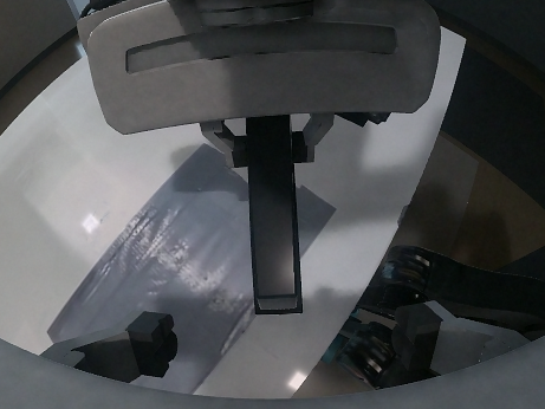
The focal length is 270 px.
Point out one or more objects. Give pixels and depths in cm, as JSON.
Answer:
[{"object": "black stapler", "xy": [270, 240], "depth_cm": 16.0}]

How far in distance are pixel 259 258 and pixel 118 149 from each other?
306 millimetres

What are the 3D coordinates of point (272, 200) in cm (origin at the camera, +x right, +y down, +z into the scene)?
(0.0, -0.3, 16.6)

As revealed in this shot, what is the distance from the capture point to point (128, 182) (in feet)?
1.046

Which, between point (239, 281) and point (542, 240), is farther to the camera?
point (542, 240)

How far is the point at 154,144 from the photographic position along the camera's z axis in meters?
0.345

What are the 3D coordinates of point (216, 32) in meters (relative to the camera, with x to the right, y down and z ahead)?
(-0.027, -0.083, 0.113)

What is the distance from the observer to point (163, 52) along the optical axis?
0.118 metres

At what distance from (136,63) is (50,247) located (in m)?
0.307

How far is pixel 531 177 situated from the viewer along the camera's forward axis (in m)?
1.147

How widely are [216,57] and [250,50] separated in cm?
1.7

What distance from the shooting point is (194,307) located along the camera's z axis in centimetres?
24.7

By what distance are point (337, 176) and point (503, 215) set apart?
4.388 ft

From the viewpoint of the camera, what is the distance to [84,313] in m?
0.242

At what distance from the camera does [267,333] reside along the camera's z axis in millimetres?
235

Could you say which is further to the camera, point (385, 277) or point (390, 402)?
point (385, 277)

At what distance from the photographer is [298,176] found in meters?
0.311

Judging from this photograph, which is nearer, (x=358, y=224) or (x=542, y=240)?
(x=358, y=224)
